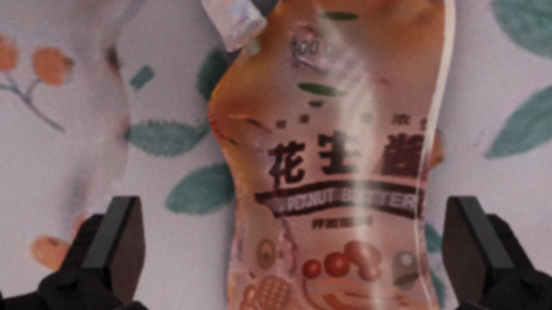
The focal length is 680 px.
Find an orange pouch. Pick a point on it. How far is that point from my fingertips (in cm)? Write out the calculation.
Where the fingertips would meet: at (293, 213), depth: about 19.7 cm
Orange pouch: at (317, 158), depth: about 27.3 cm
Ahead = object depth - fingertip depth = 27.3 - 19.7 = 7.6 cm
Right of the fingertips: about 1.2 cm
Down from the fingertips: about -1.5 cm
Distance = sqrt(ahead^2 + right^2 + down^2) = sqrt(7.6^2 + 1.2^2 + (-1.5)^2) = 7.8 cm
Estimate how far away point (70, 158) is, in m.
0.297
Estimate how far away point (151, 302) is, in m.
0.329
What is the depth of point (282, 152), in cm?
27.4
